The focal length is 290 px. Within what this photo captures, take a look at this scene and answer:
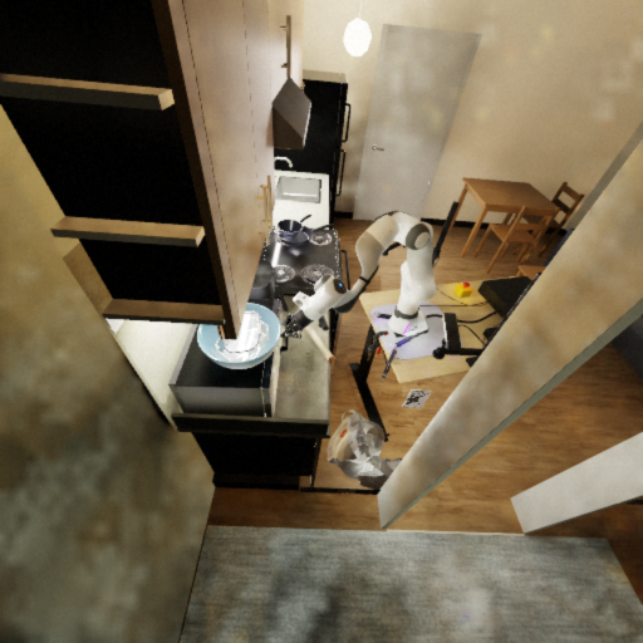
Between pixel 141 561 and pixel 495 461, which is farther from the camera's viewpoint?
pixel 495 461

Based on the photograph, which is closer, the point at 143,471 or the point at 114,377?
the point at 114,377

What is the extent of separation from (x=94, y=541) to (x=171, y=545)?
60.5cm

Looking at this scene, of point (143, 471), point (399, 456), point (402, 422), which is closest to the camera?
point (143, 471)

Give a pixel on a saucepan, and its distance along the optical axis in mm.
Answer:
(285, 229), 2198 mm

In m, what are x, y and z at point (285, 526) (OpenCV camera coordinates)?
(-0.209, 1.200, 1.723)

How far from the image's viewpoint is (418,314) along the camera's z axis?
5.326 ft

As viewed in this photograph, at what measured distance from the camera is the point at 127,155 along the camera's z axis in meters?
0.53

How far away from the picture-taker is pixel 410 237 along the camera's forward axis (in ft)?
3.71

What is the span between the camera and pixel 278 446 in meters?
1.48

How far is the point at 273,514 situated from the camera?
176.1cm

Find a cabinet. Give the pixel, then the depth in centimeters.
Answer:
(224, 119), 58.7 centimeters

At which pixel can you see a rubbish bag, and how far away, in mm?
[356,440], 1719 mm

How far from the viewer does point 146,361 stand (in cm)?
95.2

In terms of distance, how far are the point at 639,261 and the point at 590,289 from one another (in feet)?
0.28

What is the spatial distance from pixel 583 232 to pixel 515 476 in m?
2.08

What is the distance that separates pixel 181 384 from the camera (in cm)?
104.1

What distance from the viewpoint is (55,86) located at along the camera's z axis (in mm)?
416

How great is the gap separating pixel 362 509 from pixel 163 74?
210.8 cm

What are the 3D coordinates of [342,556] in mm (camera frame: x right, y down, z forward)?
(116, 1313, 1644)
